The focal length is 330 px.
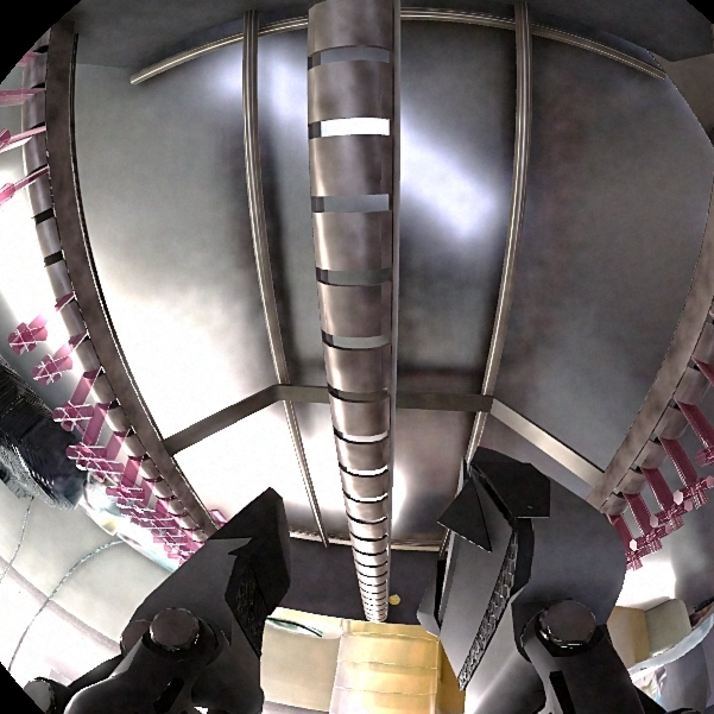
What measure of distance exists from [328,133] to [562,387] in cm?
14.0

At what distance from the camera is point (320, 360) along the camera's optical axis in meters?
0.141

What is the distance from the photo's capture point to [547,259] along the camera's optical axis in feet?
0.336

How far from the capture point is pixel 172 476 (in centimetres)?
11.1

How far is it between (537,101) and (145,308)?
18.6 cm

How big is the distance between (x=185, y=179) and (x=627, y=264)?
0.577 ft

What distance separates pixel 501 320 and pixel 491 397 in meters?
0.033

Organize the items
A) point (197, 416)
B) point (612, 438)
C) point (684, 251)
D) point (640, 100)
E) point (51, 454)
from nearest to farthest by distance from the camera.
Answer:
point (640, 100), point (684, 251), point (612, 438), point (197, 416), point (51, 454)

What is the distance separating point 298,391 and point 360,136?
0.109 m

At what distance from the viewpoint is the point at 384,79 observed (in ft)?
0.120

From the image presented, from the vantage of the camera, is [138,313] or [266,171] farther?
[138,313]

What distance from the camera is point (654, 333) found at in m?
0.105

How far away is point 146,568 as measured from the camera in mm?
308

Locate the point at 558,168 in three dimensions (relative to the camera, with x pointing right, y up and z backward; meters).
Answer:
(0.066, 0.065, -0.084)

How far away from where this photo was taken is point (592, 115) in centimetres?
7.1

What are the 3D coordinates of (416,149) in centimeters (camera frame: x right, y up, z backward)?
(1.8, 6.8, -9.2)

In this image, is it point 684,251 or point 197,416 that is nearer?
point 684,251

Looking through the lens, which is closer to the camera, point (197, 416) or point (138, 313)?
point (138, 313)

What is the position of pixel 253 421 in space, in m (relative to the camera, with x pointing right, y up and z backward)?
(-0.056, -0.034, -0.169)

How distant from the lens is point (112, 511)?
240 mm

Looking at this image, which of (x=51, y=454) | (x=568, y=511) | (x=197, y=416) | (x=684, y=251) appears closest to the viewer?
(x=568, y=511)

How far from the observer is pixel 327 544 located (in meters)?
0.216

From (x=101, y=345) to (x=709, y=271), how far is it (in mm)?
159
